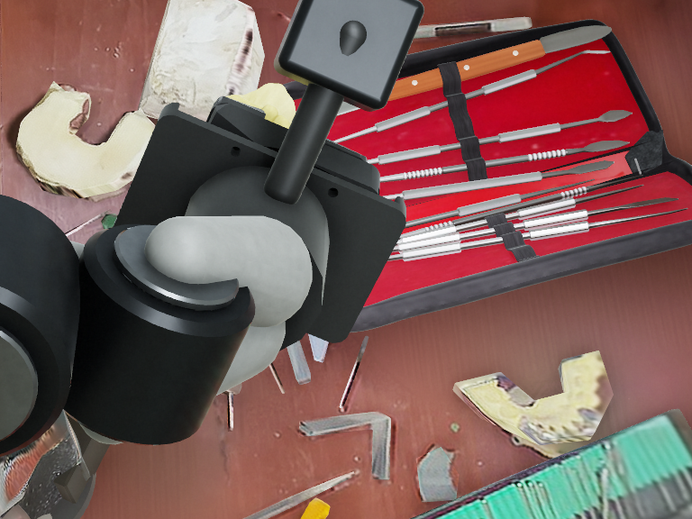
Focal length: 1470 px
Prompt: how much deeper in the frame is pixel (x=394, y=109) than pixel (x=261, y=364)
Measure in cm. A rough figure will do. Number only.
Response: 26

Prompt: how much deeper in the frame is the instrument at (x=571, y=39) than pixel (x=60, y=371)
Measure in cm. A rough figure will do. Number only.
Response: 37

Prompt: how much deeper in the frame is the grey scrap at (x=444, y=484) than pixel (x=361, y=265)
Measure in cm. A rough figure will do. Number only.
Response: 13

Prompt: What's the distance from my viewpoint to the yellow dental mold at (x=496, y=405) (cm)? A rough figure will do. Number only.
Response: 70

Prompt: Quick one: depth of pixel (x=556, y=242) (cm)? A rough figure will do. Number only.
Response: 71

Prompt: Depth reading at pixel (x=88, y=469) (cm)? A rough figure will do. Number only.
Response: 68

